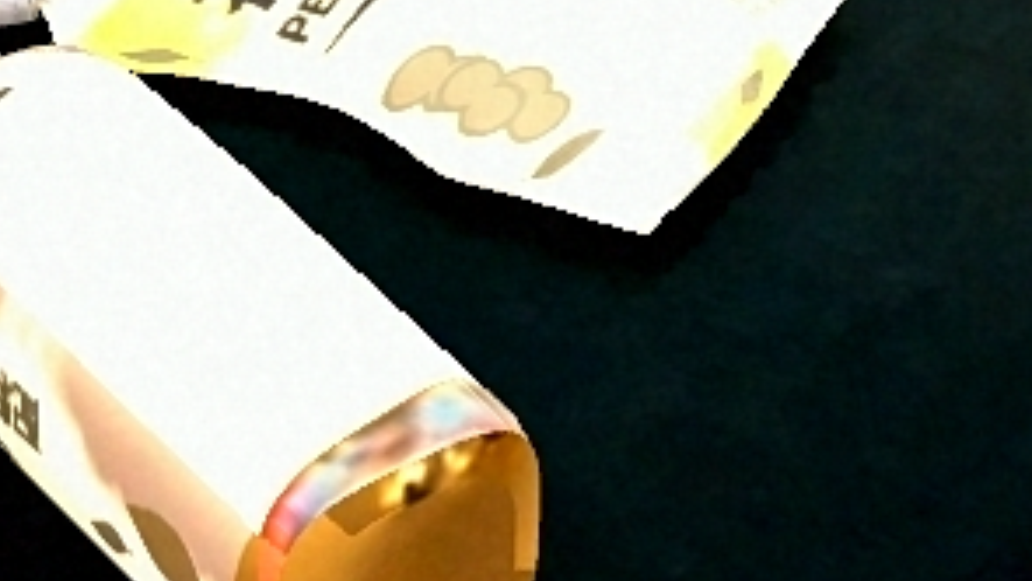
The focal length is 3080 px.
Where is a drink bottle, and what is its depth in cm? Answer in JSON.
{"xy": [211, 393], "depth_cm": 52.5}
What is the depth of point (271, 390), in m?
0.525
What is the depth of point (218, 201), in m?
0.560
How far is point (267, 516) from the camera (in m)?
0.511
